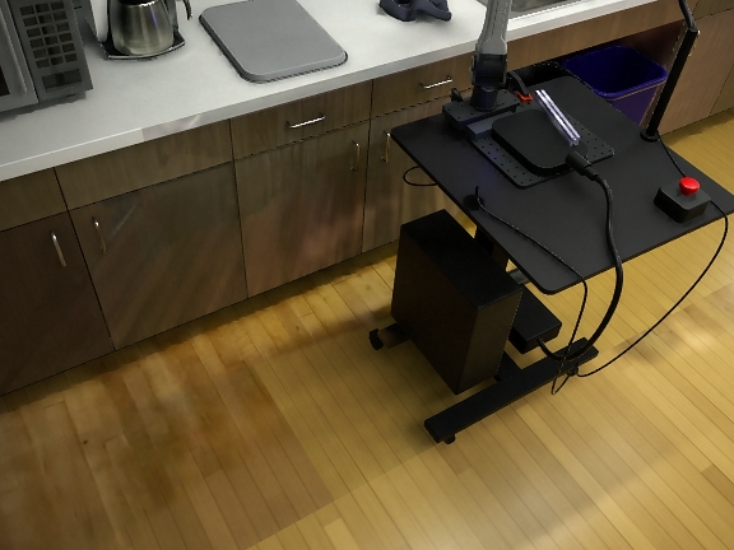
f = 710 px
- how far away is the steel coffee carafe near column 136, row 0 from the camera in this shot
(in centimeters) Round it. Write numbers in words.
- one hundred seventy-five centimetres
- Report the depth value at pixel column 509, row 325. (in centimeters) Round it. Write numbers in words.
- one hundred ninety-four centimetres
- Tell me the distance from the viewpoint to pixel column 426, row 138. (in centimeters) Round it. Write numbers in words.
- one hundred seventy-six centimetres
